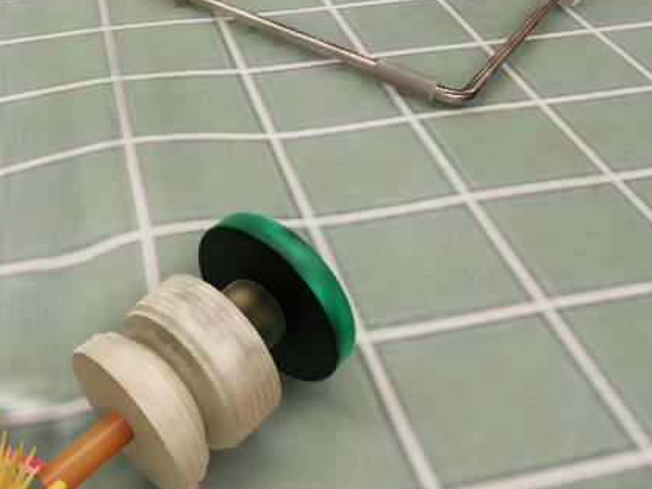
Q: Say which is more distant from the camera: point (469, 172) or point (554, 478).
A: point (469, 172)
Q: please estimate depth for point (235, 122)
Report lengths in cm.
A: 21.4 cm
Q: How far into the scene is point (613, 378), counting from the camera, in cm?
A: 17.2 cm
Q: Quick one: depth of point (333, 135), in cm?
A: 21.9 cm
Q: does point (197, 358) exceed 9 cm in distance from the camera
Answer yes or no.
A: yes
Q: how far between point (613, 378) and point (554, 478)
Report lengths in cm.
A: 3.2 cm
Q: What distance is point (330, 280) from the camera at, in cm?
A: 13.2 cm
